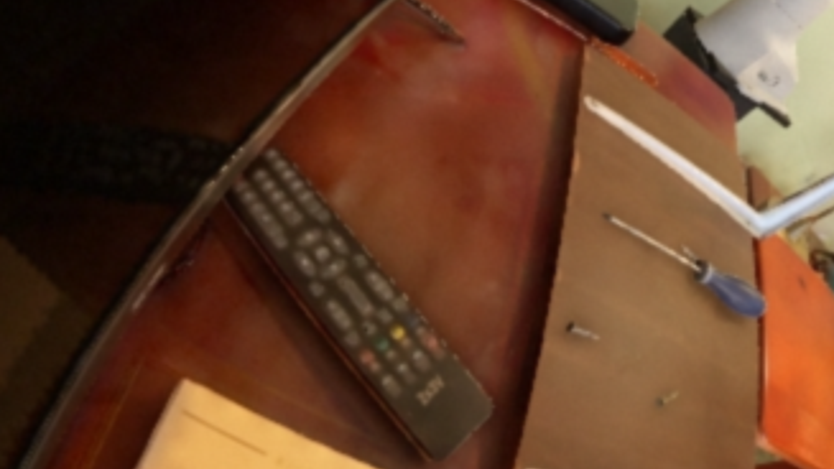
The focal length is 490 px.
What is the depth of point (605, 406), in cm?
28.8
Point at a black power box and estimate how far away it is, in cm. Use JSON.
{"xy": [577, 1], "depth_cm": 45.2}
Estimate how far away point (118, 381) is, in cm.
22.3
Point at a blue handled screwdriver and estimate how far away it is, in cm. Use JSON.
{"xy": [751, 302], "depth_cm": 34.1}
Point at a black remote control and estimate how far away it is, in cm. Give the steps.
Location: (409, 355)
Edges: (321, 331), (387, 276)
Size in the image = sqrt((387 - 321)^2 + (331 - 276)^2) = 86 px
Actual size ≈ 4.9 cm
Depth = focal length * actual size / size in the image = 490 * 4.9 / 86 = 27.9 cm
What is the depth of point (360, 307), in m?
0.261
